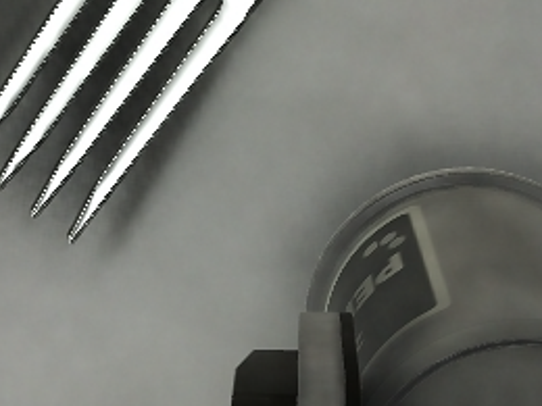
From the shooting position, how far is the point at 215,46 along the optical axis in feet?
0.68

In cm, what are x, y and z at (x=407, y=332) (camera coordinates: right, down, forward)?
(1.6, 1.5, 16.0)

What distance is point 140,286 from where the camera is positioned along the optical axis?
0.22 metres

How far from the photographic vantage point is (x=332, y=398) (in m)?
0.14

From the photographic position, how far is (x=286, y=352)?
0.16 metres

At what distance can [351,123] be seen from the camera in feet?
0.70

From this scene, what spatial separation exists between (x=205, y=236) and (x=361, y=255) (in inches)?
1.44

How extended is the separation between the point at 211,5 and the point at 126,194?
33 millimetres

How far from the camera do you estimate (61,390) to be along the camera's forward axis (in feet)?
0.75

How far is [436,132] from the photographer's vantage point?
8.44 inches

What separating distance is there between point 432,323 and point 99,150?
76mm

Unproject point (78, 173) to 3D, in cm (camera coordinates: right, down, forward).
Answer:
(-3.0, -0.5, 21.6)

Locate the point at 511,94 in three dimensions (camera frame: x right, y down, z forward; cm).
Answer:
(3.7, -1.7, 21.3)

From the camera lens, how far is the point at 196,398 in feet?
0.75

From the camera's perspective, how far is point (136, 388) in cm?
22.7
